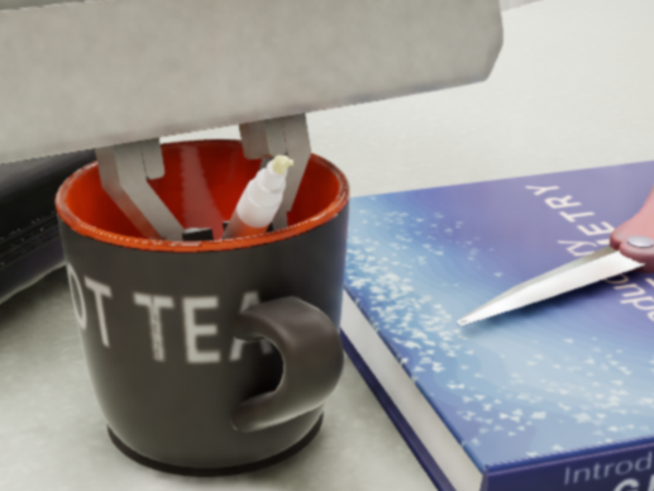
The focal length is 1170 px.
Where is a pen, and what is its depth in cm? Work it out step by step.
Pixel: (267, 195)
Edge pixels: (242, 192), (276, 209)
Span in pixels = √((276 - 242)² + (209 - 192)²) = 38 px
Real span ≈ 1.0 cm
Depth = focal length · real span / span in pixels = 1170 · 1.0 / 38 = 30.8 cm
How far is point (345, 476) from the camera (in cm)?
35.8
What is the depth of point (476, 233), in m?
0.467
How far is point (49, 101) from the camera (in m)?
0.315
